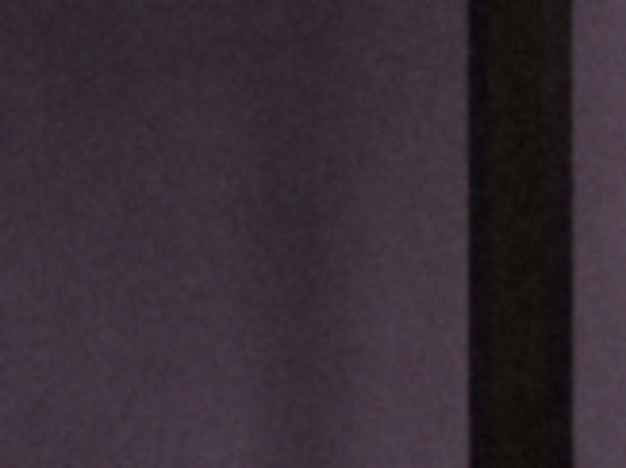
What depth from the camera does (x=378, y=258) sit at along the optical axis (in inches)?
6.46

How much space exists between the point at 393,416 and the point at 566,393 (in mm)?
84

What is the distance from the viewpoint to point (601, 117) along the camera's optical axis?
0.536 feet

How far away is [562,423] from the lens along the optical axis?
0.258 feet

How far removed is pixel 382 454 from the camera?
162 mm

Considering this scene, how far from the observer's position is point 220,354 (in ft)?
0.54

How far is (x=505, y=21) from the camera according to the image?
0.257ft

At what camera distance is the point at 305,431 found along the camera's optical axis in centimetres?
16.3

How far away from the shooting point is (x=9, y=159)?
0.17 meters

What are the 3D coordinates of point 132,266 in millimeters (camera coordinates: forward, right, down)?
(166, -19, 4)

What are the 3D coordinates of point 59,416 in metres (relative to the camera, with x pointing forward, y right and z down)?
(0.165, -0.027, 0.020)

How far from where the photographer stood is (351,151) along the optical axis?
0.542ft

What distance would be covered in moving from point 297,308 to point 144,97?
0.03m

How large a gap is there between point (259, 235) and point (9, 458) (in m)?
0.04

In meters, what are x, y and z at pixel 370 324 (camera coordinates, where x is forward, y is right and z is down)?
(0.163, 0.006, 0.010)
